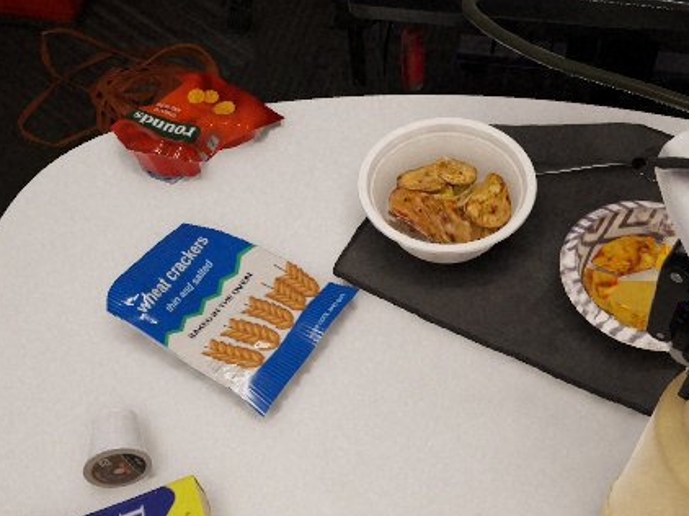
[request] The red snack bag seen at (178,151) and the chair seen at (235,20): which is further from the camera?
[reply] the chair
[request] Let me know the depth of the point at (105,79). [inches]
[reply] 79.6 inches
[request] What is the direct line distance between the small white coffee pod seen at (128,453) and the chip seen at (634,255)? [inches]
[reply] 17.8 inches
[request] Based on this photo, what's the distance between the red snack bag seen at (178,151) and the blue snack bag seen at (193,276)? [inches]
[reply] 5.6 inches
